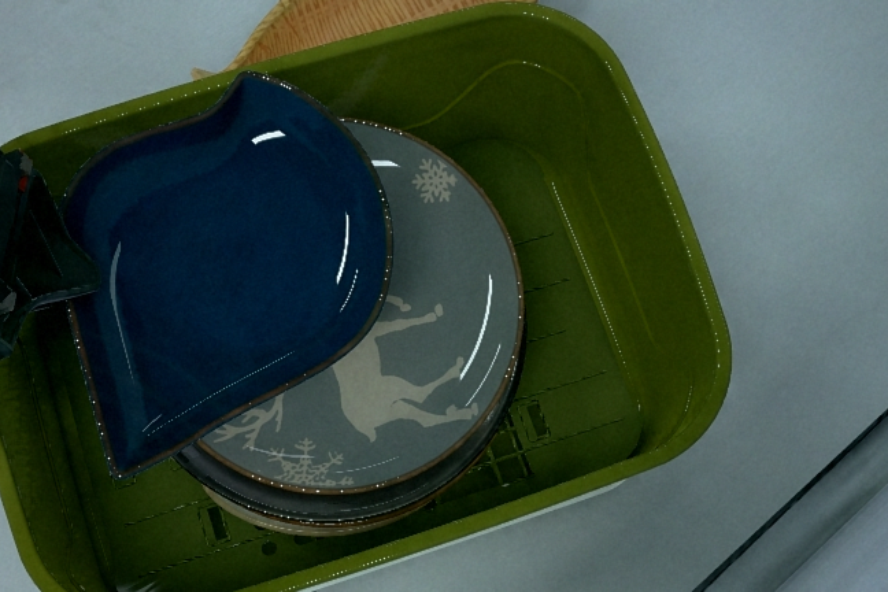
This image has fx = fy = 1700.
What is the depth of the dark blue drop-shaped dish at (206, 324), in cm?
86.2
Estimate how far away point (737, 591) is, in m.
1.050
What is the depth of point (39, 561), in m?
0.840
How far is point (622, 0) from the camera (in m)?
1.145
